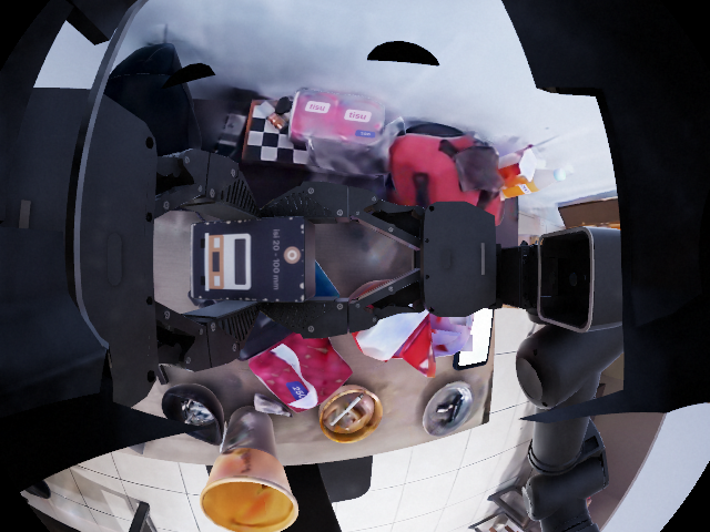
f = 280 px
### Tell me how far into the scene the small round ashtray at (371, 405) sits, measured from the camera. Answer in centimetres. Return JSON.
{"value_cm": 39.9}

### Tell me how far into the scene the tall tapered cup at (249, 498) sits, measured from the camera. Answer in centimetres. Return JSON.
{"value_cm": 23.1}

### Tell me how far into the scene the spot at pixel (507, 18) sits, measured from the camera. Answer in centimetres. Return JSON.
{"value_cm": 26.4}

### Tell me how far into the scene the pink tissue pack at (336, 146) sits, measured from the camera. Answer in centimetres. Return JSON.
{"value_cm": 54.7}

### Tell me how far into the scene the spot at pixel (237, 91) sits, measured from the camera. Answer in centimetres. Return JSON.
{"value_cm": 55.5}

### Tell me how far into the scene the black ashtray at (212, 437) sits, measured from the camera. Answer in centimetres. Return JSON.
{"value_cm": 29.5}

